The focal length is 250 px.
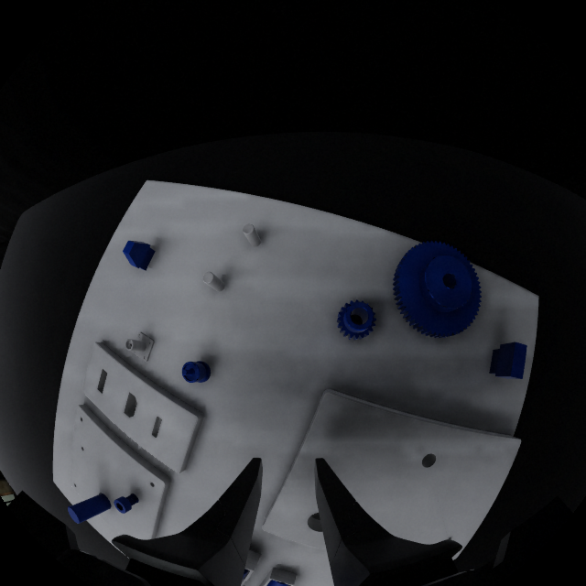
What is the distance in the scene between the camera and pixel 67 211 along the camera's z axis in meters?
0.238

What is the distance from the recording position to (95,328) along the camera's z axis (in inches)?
6.64

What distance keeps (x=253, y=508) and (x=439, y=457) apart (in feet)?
0.346

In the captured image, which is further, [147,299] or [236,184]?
[236,184]

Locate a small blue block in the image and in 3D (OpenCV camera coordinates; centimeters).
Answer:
(140, 259), at (-11.8, -2.6, 16.4)

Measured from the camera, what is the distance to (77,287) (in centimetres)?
19.3

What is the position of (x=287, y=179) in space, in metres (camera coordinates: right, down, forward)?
(-0.004, -0.094, 0.189)

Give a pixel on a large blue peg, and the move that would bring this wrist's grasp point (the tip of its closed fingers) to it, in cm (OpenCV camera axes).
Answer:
(103,496), offset (-16.4, 9.3, 1.3)

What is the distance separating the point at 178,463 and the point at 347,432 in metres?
0.113

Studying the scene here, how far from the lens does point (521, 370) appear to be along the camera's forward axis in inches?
3.80

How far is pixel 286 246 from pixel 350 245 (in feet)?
0.142

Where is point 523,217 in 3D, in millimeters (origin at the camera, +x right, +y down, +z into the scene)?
(221, -72, 154)

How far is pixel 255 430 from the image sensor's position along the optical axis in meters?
0.134

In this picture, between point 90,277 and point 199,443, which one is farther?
point 90,277

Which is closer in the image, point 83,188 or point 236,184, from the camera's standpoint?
point 236,184

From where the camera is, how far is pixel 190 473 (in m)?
0.128

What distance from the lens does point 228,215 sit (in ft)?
0.584

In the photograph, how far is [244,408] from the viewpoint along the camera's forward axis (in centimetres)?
13.8

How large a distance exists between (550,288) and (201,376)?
0.292 m
